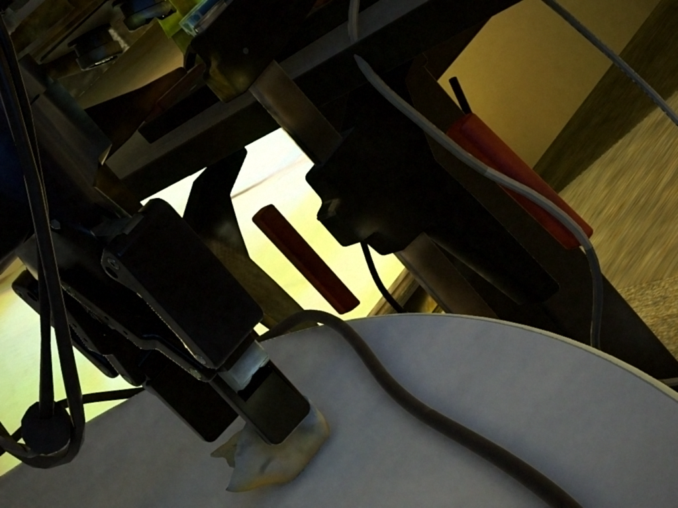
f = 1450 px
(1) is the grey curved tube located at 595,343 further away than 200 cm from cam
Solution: No
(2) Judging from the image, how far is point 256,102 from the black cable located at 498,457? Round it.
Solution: 34 cm
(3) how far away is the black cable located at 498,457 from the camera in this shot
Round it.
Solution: 45 cm
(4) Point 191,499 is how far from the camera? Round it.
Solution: 65 cm
